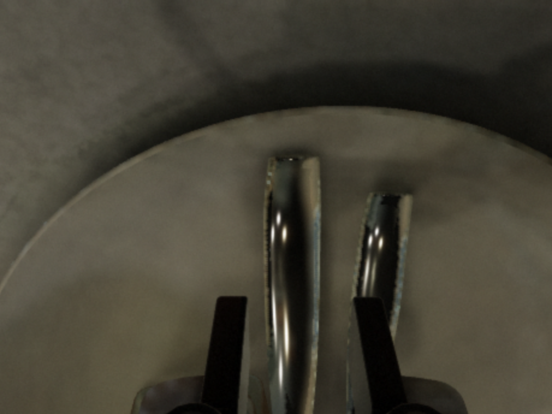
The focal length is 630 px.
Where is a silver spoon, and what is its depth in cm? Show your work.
Location: (285, 332)
Edge pixels: (266, 336), (318, 336)
Size in the image = 318 - 266 = 52 px
Real size ≈ 1.6 cm
Depth = focal length × real size / size in the image = 630 × 1.6 / 52 = 19.4 cm
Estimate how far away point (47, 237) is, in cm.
16.6
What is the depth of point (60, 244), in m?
0.172
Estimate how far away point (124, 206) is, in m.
0.172
